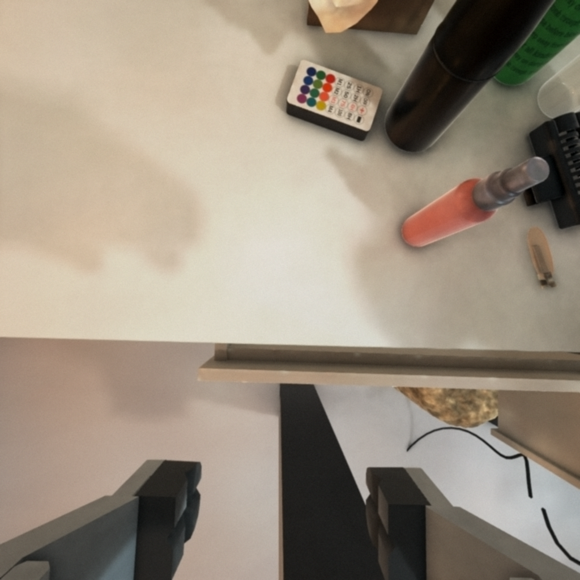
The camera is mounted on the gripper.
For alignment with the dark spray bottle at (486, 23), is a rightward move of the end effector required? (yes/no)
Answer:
Yes
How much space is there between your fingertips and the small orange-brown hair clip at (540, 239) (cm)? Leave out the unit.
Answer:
30.4
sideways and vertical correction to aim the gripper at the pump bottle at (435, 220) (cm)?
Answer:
right by 10.7 / up by 11.6
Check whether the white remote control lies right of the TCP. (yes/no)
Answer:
Yes
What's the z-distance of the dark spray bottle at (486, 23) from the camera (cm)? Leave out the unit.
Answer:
14.4
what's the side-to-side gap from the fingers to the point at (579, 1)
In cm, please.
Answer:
right by 20.6
